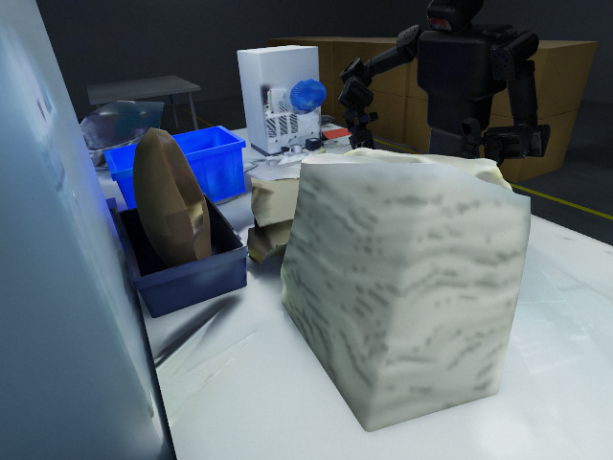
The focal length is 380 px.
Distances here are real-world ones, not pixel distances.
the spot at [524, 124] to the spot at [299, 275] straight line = 1.1 m.
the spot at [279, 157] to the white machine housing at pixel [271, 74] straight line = 0.4 m.
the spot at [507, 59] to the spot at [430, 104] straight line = 0.4 m.
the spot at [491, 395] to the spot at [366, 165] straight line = 0.5 m.
